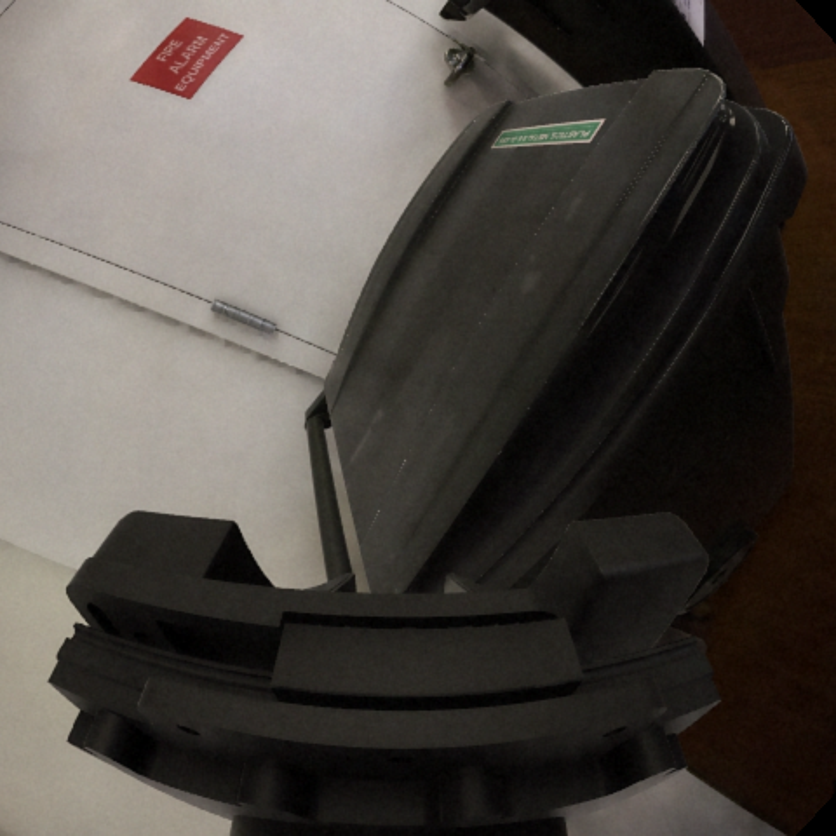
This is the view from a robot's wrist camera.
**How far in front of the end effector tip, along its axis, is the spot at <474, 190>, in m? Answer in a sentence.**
Counting only the direction the gripper points, the spot at <474, 190> is ahead of the jaw tips by 0.358 m.

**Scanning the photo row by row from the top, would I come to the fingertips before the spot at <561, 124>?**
No.

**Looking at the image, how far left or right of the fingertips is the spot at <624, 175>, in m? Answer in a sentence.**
Seen from the wrist camera, the spot at <624, 175> is offset from the fingertips by 0.137 m to the right.

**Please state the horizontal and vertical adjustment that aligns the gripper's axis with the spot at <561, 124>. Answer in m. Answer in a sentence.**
The gripper should go 0.153 m to the right and 0.248 m up.

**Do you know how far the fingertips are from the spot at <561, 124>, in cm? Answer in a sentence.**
The Euclidean distance from the gripper fingertips to the spot at <561, 124> is 40.2 cm.

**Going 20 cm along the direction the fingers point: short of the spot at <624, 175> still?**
No.

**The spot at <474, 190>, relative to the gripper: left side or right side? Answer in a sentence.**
With respect to the fingers, the spot at <474, 190> is located on the right.

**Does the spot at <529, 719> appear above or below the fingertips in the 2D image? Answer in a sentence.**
In the 2D image, the spot at <529, 719> is below the fingertips.

